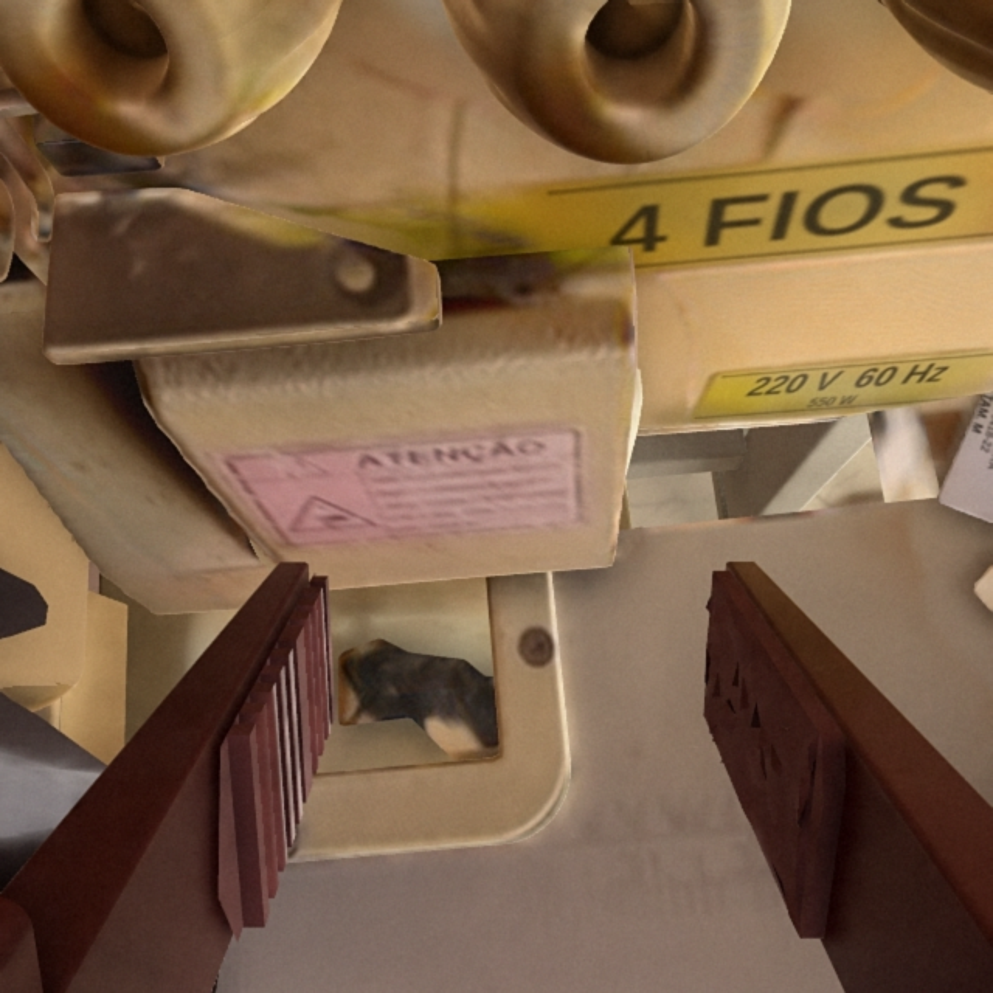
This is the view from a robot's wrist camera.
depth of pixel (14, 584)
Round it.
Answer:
about 15 cm
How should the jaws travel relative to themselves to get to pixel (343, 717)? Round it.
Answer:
5 cm left / 8 cm down / 13 cm forward
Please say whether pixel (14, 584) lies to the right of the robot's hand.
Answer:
nope
